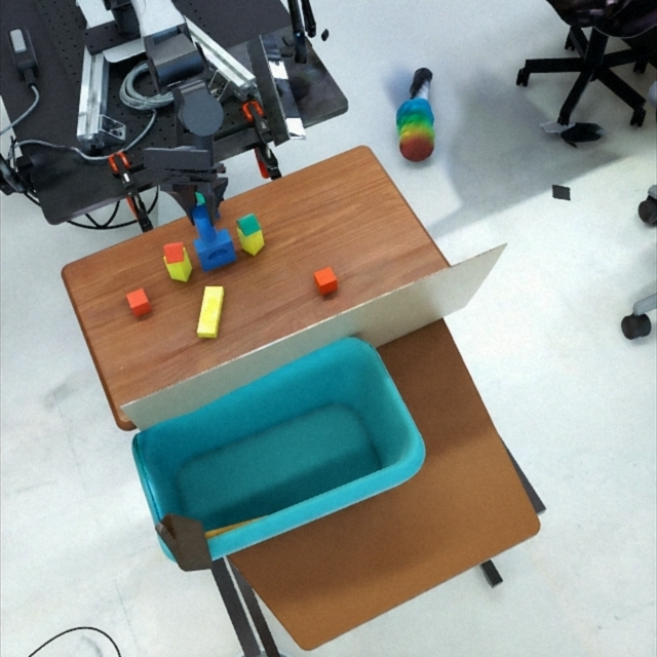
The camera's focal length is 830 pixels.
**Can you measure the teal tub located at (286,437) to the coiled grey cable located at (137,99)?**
The teal tub located at (286,437) and the coiled grey cable located at (137,99) sit about 0.70 m from each other.

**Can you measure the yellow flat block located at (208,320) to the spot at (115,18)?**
The yellow flat block located at (208,320) and the spot at (115,18) sit about 0.67 m from each other.

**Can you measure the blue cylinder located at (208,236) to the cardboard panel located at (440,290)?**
The blue cylinder located at (208,236) and the cardboard panel located at (440,290) sit about 0.38 m from each other.

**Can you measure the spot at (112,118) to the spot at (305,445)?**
The spot at (112,118) and the spot at (305,445) sit about 0.73 m from each other.

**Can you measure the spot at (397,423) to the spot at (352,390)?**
The spot at (397,423) and the spot at (352,390) sit about 0.15 m from each other.

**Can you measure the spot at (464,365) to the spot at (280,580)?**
The spot at (464,365) and the spot at (280,580) sit about 0.48 m from each other.

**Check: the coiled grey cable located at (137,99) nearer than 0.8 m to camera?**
Nope

